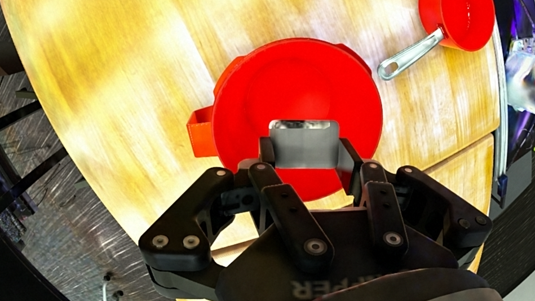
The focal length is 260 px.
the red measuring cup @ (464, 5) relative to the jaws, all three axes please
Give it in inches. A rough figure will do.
right: 9 inches / up: 5 inches / forward: 4 inches
